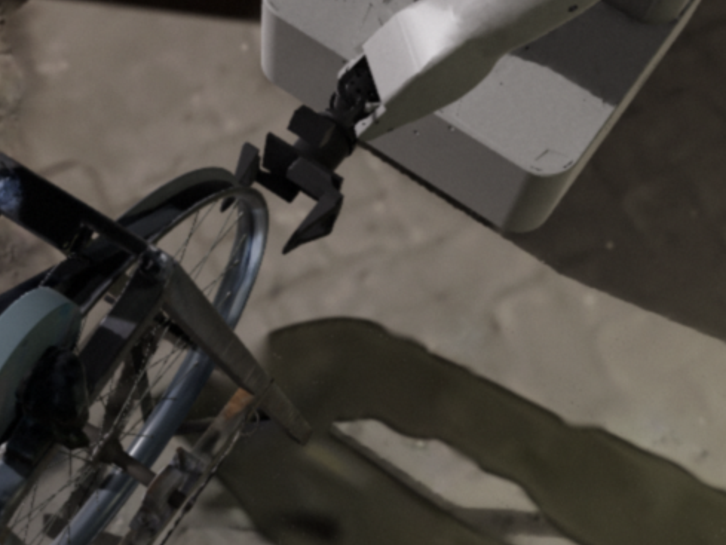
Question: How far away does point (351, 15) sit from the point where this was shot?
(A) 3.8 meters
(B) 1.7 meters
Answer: (B)

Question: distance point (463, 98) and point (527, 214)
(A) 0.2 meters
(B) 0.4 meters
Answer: (A)

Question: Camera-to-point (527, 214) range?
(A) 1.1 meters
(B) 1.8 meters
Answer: (B)

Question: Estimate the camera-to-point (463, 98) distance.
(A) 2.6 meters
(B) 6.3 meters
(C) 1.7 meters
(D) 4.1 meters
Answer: (C)

